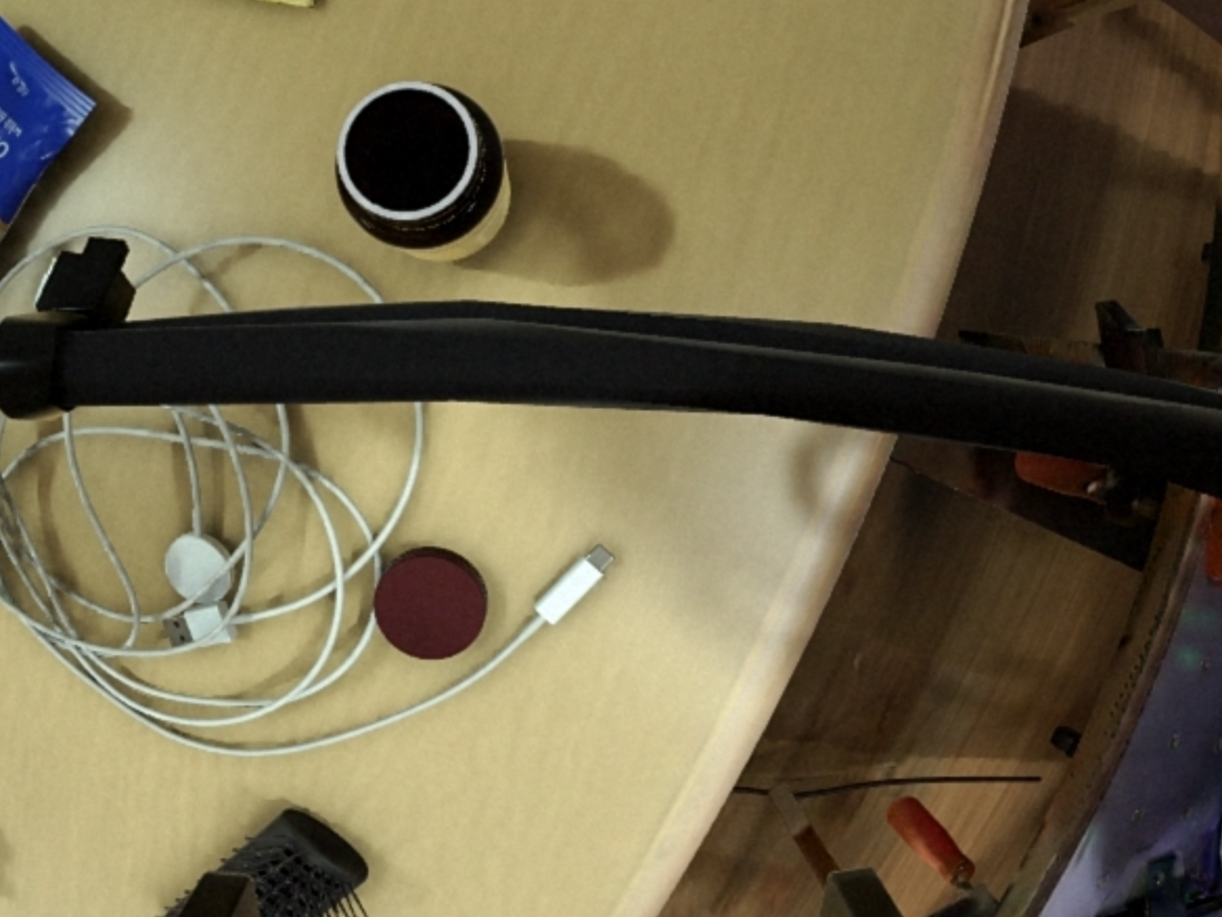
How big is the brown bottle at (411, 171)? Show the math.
Real size ≈ 4.6 cm
Opposite edges: (334, 171), (505, 171)
Size in pixels = 505 - 334 = 171 px
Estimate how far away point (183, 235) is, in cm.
28.8
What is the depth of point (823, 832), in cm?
110.4
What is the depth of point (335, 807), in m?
0.304
